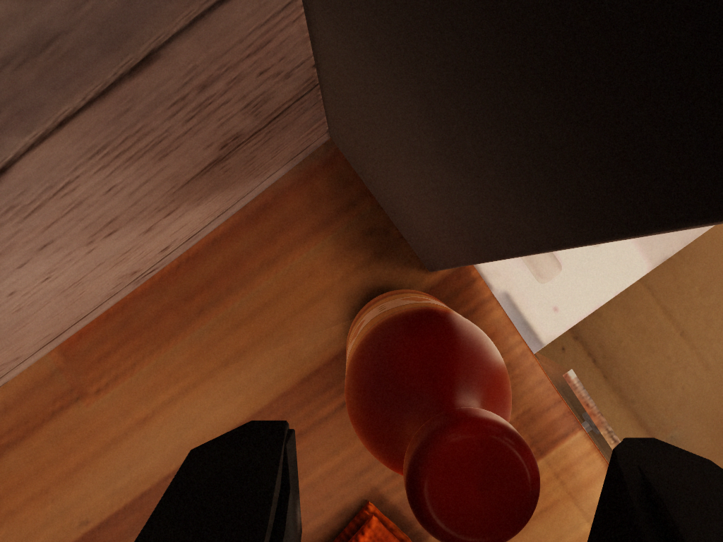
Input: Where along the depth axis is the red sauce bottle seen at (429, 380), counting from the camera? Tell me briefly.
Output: Roughly 4.1 inches.
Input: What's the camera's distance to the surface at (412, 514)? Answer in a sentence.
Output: It's roughly 7.5 inches from the lens.
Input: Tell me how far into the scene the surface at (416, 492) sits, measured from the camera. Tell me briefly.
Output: 3.0 inches.
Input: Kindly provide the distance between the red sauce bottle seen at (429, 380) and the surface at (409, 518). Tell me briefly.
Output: Estimated: 4.0 inches.
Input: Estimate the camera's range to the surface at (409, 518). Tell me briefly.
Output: Approximately 7.5 inches.
